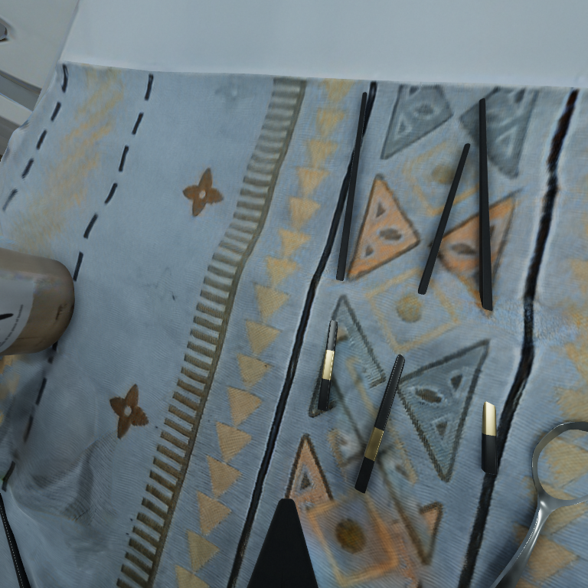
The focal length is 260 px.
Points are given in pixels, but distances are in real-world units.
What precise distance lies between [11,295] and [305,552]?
0.274 m

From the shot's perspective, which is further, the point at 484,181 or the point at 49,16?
the point at 49,16

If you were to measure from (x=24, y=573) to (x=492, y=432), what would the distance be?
0.387 meters

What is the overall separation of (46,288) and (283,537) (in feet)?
0.911

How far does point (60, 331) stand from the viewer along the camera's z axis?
24.5 cm

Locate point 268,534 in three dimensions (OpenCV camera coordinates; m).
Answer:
(-0.007, 0.064, 0.070)

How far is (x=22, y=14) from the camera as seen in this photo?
347 millimetres

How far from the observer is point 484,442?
151mm

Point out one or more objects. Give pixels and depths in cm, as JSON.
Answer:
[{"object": "silver spoon", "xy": [528, 545], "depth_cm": 13.8}, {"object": "black chopstick", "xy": [387, 401], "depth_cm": 16.7}]

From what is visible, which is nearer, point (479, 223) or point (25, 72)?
point (479, 223)

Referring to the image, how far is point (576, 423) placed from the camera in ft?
0.456

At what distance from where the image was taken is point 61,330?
0.806ft

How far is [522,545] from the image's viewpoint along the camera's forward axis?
0.139 meters

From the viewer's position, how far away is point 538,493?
0.467ft

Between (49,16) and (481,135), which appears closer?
(481,135)

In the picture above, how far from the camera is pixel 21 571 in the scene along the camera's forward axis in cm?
22.3

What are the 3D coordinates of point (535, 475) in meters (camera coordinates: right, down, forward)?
(0.134, 0.101, 0.145)
